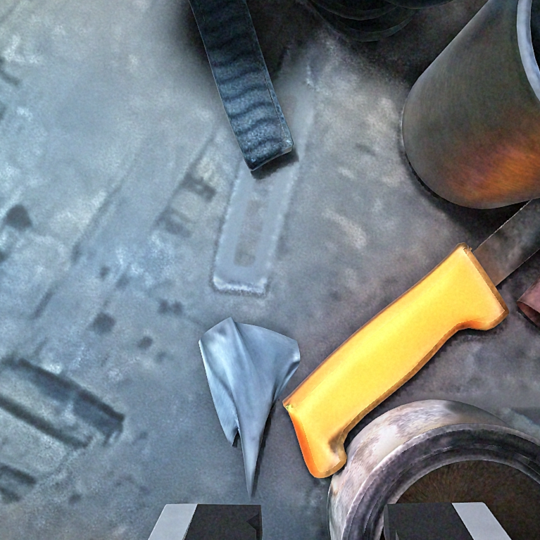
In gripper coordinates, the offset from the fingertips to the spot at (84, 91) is 10.3 centimeters left, 11.8 centimeters up and 16.8 centimeters forward.
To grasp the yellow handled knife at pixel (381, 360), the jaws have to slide right.
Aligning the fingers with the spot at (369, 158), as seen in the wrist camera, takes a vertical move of 8.8 centimeters up.
